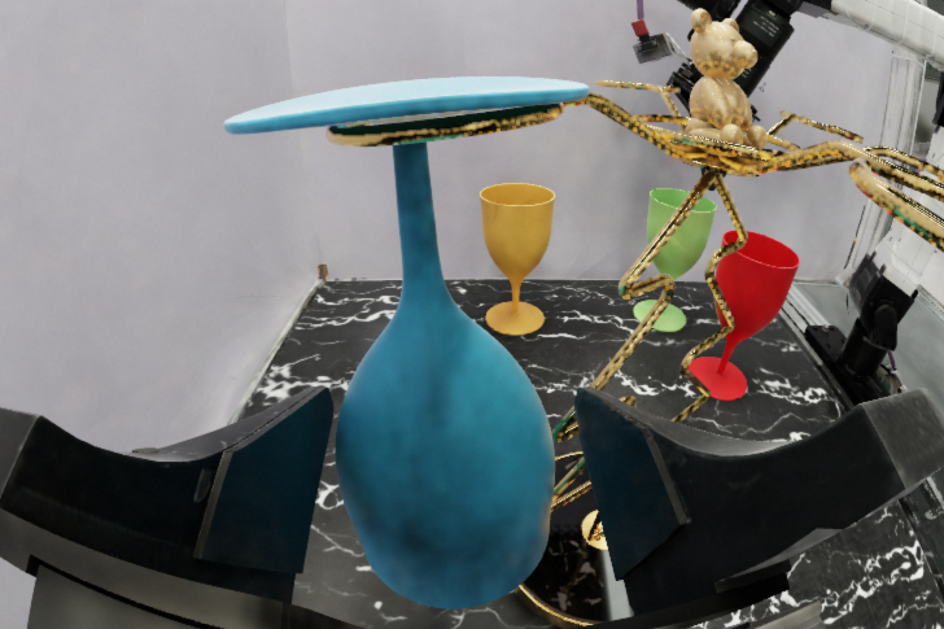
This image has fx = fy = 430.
### How far forward is the gold wine glass rack seen at (726, 108), measured from the fingertips along where the gripper points?
Options: 1.1 cm | 2.1 cm | 4.1 cm | 8.0 cm
4.1 cm

### Tell me the sideways offset of the yellow orange wine glass seen at (502, 206) relative to the end effector.
Options: 5.1 cm to the right | 5.1 cm to the left
5.1 cm to the right

### How should I move, left or right, to get my gripper in line with the gold wine glass rack seen at (726, 108)?
Options: right | left
right

### How far ahead, along the approach direction, is the yellow orange wine glass seen at (502, 206) from the gripper fingers?
Options: 14.4 cm | 29.8 cm | 7.0 cm
29.8 cm

### Give the lateral move that would center the gripper on point (731, 110).
Options: 9.5 cm to the right | 9.5 cm to the left
9.5 cm to the right

